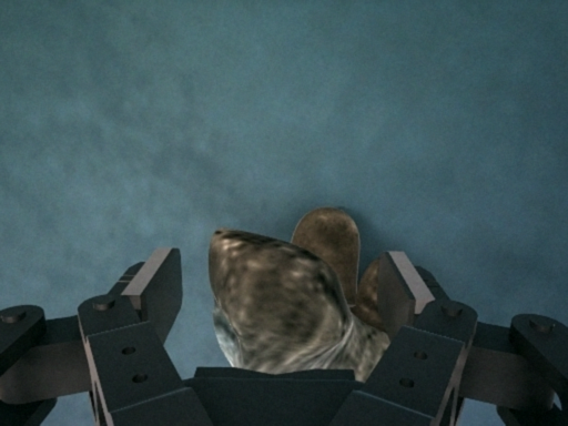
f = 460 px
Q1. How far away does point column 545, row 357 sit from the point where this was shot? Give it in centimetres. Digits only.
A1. 9.3

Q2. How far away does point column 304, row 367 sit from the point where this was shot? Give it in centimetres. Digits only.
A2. 16.1

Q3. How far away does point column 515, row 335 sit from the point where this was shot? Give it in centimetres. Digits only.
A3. 10.4

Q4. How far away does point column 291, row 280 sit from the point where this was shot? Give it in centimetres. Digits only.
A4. 15.5

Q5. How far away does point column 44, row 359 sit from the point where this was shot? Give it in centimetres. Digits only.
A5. 10.4

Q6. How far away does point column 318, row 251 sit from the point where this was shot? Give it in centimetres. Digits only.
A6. 19.3

